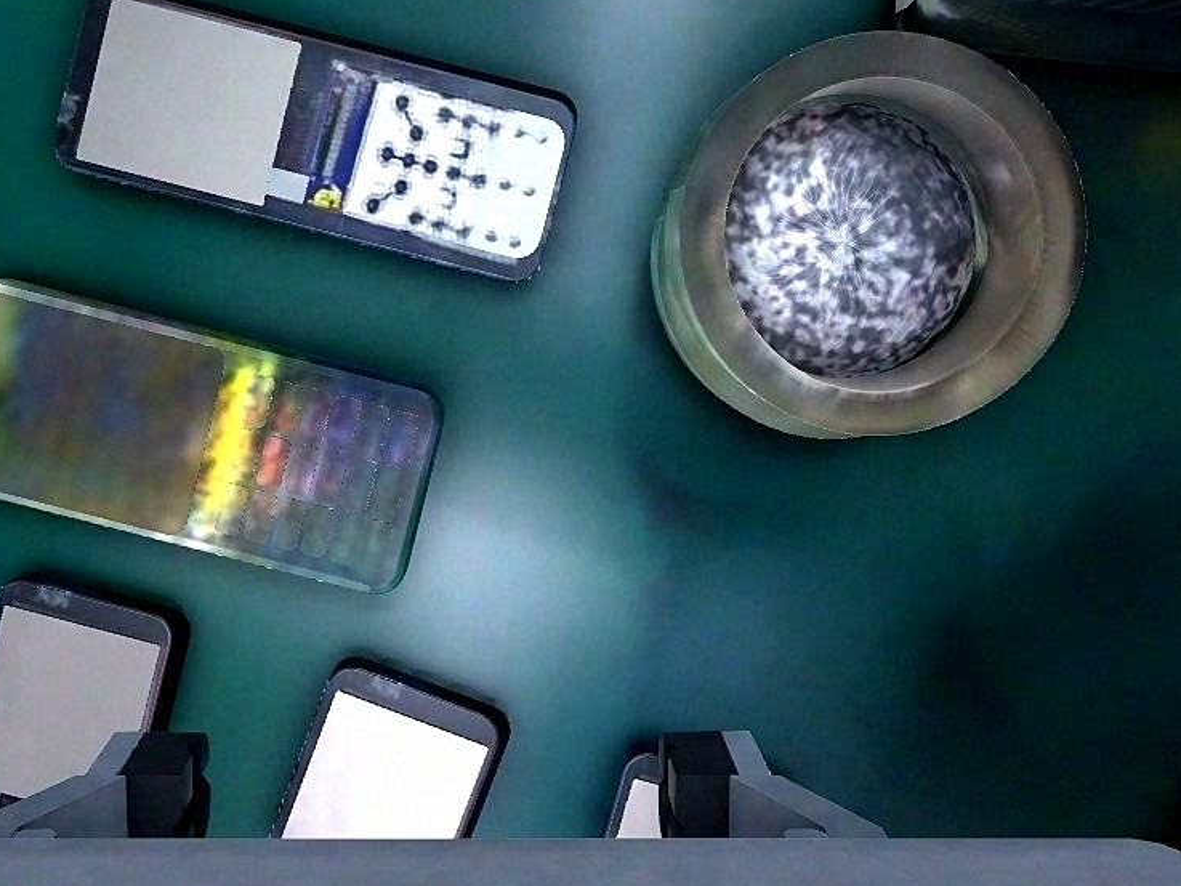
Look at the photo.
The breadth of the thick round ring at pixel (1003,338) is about 9.1 cm.
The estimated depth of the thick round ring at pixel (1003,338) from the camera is 26.2 cm.
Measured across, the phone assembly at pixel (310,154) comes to 5.1 cm.
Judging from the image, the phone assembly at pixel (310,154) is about 12.9 cm long.
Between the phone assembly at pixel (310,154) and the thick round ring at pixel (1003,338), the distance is 17.2 cm.
